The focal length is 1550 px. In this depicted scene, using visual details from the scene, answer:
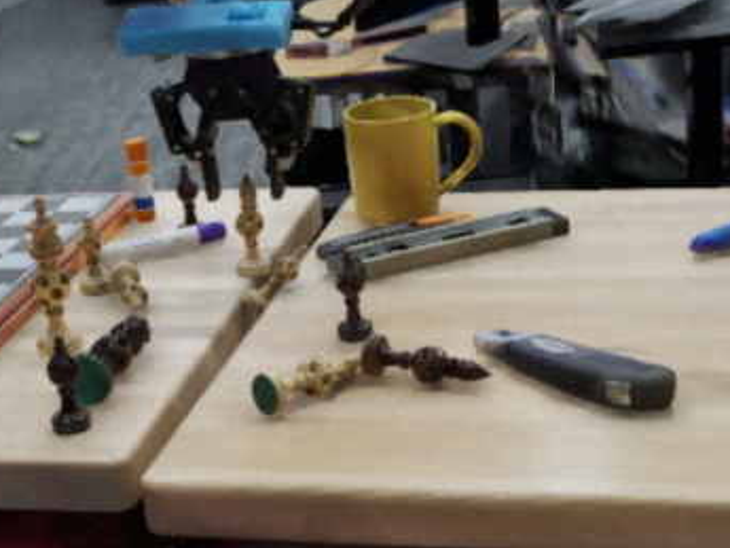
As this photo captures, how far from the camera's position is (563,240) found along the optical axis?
4.419ft

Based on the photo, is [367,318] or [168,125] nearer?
[367,318]

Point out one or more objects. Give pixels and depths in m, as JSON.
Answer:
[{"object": "hex key", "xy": [722, 238], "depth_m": 1.274}, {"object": "yellow mug", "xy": [407, 174], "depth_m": 1.402}]

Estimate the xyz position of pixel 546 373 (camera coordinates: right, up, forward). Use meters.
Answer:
(0.123, -0.067, 1.058)

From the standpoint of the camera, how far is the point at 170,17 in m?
1.184

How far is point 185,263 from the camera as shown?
138.0cm

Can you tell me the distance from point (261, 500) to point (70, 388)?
176 millimetres

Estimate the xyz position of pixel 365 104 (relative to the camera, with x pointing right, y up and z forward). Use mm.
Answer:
(0, 159, 1453)

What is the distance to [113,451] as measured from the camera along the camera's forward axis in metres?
1.035

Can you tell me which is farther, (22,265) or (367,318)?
(22,265)

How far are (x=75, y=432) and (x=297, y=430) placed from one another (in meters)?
0.155

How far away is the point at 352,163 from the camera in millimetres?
1419

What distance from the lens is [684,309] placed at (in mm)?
1177

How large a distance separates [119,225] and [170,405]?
0.405m

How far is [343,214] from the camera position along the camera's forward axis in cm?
146.8

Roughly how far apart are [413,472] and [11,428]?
0.301 m

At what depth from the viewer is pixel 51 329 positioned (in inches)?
47.41
